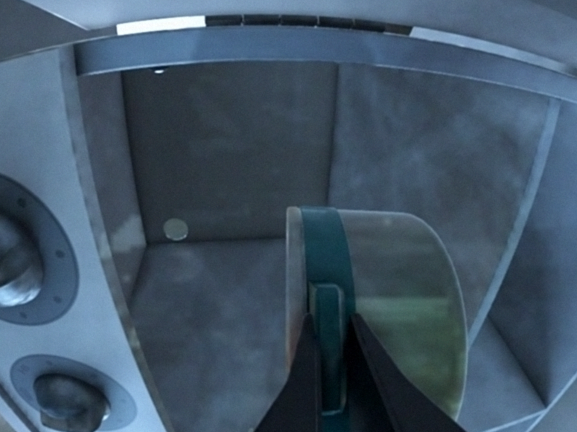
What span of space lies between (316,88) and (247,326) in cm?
24.4

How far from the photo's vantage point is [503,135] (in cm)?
13.0

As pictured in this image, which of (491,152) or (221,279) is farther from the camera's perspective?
(221,279)

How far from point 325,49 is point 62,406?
155 millimetres

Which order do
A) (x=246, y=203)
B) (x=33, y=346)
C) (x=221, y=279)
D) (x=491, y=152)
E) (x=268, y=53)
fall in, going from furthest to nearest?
(x=246, y=203) → (x=221, y=279) → (x=491, y=152) → (x=33, y=346) → (x=268, y=53)

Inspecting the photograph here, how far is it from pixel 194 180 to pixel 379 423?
36.6 centimetres

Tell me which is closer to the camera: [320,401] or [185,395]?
[320,401]

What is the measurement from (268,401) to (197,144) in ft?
0.861

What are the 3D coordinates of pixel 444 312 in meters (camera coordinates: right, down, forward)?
(0.049, 0.030, 0.107)

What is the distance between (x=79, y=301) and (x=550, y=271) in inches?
12.59

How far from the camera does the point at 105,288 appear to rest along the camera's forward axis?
0.333ft

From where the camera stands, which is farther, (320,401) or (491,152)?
(491,152)

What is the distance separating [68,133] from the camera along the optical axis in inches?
3.07

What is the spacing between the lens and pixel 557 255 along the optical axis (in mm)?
244

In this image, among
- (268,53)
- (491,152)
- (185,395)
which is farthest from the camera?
(185,395)

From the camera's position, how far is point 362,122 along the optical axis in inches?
11.88

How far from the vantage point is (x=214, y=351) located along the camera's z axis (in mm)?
295

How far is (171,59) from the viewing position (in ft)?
0.268

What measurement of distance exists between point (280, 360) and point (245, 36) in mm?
264

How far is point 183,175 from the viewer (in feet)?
1.296

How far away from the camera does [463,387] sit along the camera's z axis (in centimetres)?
10.3

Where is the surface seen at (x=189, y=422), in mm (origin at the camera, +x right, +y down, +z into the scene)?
(-72, 149, 233)

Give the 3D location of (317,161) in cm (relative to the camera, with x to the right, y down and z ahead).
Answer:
(3.2, -6.0, 40.9)
